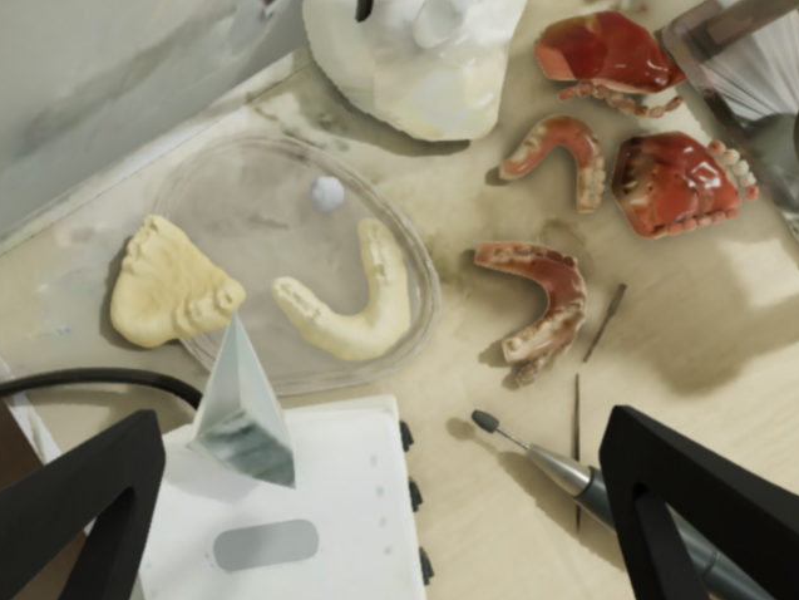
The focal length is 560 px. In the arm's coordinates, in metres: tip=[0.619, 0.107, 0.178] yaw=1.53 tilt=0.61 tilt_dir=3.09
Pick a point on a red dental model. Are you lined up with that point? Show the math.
Red dental model: pixel (615, 59)
Spot straight below the gripper: (371, 380)
Gap right in the image ≈ 0.115 m
Gap up in the image ≈ 0.157 m
Image right, in the arm's axes = (cos(yaw), sin(yaw)) = (cos(1.53), sin(1.53)) = (0.041, 0.999)
Image up, in the arm's axes = (-sin(yaw), cos(yaw)) = (-0.999, 0.041)
Move = gap right × image right + gap up × image up = 0.115 × (0.041, 0.999) + 0.157 × (-0.999, 0.041) = (-0.152, 0.121) m
Target = tip + move = (0.619, 0.107) + (-0.152, 0.121) = (0.467, 0.228) m
Length of the move = √((-0.152)² + 0.121²) = 0.194 m
Lined up (within 0.02 m)? 0.194 ≥ 0.02, so no
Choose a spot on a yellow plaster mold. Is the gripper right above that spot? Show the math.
Yellow plaster mold: pixel (354, 330)
Spot straight below the gripper: (371, 380)
Gap right in the image ≈ -0.009 m
Gap up in the image ≈ 0.025 m
Image right, in the arm's axes = (cos(yaw), sin(yaw)) = (cos(1.53), sin(1.53)) = (0.041, 0.999)
Image up, in the arm's axes = (-sin(yaw), cos(yaw)) = (-0.999, 0.041)
Move = gap right × image right + gap up × image up = -0.009 × (0.041, 0.999) + 0.025 × (-0.999, 0.041) = (-0.025, -0.008) m
Target = tip + move = (0.619, 0.107) + (-0.025, -0.008) = (0.594, 0.099) m
Length of the move = √((-0.025)² + (-0.008)²) = 0.026 m
Lined up (within 0.02 m)? 0.026 ≥ 0.02, so no
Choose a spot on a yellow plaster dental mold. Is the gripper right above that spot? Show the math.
Yellow plaster dental mold: pixel (157, 278)
Spot straight below the gripper: (371, 380)
Gap right in the image ≈ -0.108 m
Gap up in the image ≈ 0.050 m
Image right, in the arm's axes = (cos(yaw), sin(yaw)) = (cos(1.53), sin(1.53)) = (0.041, 0.999)
Image up, in the arm's axes = (-sin(yaw), cos(yaw)) = (-0.999, 0.041)
Move = gap right × image right + gap up × image up = -0.108 × (0.041, 0.999) + 0.050 × (-0.999, 0.041) = (-0.054, -0.106) m
Target = tip + move = (0.619, 0.107) + (-0.054, -0.106) = (0.565, 0.001) m
Length of the move = √((-0.054)² + (-0.106)²) = 0.119 m
Lined up (within 0.02 m)? 0.119 ≥ 0.02, so no
